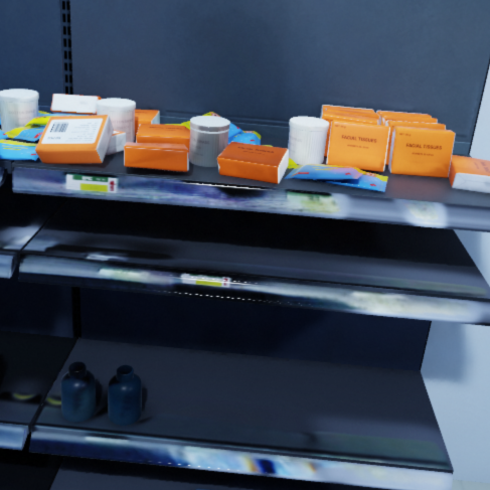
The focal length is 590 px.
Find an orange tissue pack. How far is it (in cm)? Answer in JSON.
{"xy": [145, 159], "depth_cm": 100.2}
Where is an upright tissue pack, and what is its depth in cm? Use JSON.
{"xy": [350, 139], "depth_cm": 111.6}
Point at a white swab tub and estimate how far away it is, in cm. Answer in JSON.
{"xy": [31, 97], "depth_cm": 115.7}
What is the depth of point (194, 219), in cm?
129.8
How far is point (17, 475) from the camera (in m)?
1.440
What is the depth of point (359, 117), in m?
1.167
